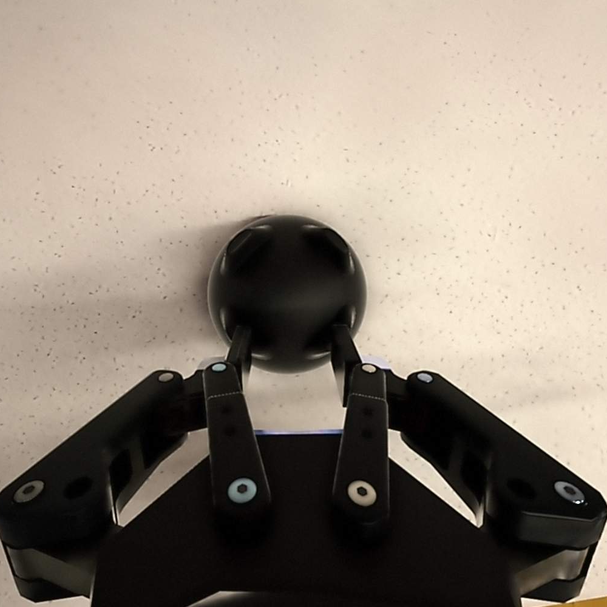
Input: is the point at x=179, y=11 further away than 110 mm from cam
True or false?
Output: True
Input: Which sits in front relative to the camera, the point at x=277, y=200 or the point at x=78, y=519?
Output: The point at x=78, y=519
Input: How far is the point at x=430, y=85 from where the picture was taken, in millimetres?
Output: 267 mm
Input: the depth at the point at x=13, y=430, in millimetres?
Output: 247 mm
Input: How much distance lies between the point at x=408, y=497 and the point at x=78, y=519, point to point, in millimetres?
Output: 74 mm
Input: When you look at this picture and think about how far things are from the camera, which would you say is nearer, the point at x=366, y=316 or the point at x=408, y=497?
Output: The point at x=408, y=497
